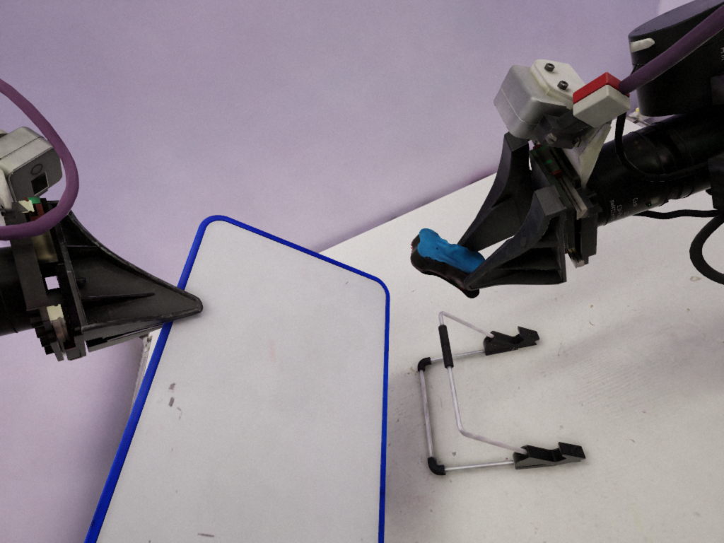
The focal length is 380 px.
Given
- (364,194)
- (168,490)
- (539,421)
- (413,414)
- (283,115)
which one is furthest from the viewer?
(364,194)

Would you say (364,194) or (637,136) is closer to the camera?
(637,136)

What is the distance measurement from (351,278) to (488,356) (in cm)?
25.7

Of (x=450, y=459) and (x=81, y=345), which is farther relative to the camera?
(x=450, y=459)

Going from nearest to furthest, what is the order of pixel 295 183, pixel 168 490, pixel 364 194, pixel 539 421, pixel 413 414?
pixel 168 490 < pixel 539 421 < pixel 413 414 < pixel 295 183 < pixel 364 194

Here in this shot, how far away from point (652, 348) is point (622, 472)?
0.161m

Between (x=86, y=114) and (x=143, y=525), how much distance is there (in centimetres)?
58.6

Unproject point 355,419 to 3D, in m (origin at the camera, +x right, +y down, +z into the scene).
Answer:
(-0.006, 0.135, 0.343)

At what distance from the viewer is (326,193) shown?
747 mm

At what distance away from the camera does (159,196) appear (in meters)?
0.676

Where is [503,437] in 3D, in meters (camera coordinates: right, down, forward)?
(0.174, 0.205, 0.466)

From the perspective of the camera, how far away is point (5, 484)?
1.726ft

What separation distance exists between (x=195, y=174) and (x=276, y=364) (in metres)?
0.477

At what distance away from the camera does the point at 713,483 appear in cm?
37.3

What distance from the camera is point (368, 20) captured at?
566mm

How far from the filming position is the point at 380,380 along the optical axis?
37.6 centimetres

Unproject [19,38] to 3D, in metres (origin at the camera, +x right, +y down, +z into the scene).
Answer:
(-0.448, -0.305, 0.493)

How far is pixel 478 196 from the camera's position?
2.504ft

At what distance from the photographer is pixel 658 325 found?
0.485m

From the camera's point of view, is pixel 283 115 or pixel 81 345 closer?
pixel 81 345

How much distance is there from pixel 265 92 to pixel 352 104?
0.473 feet

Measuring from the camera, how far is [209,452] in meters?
0.268

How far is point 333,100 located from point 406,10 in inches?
6.65
